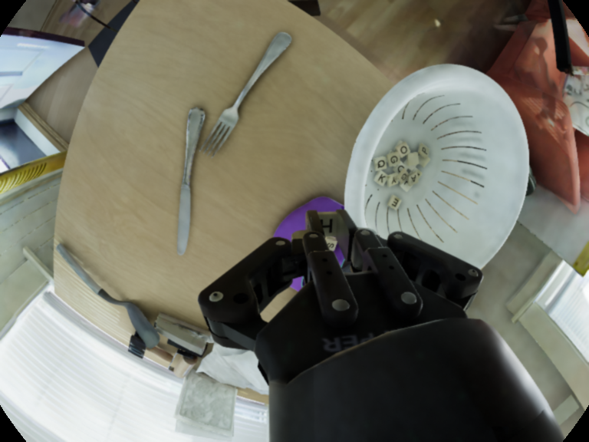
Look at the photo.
* **camera proximity the butter knife @ (194, 120) vs the pale rectangular panel @ (183, 427):** the butter knife
* **dist the butter knife @ (194, 120) to the white colander @ (495, 214):** 44.7 cm
* **front-most of the barrier post @ (31, 169), the silver fork @ (230, 117):** the silver fork
